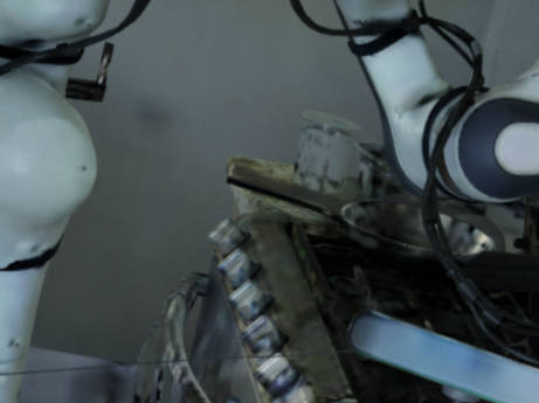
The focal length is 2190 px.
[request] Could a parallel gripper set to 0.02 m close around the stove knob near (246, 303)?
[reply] No
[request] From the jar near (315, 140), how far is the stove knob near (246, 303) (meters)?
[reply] ~0.68 m
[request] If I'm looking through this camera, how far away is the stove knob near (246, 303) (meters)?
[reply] ~2.69 m
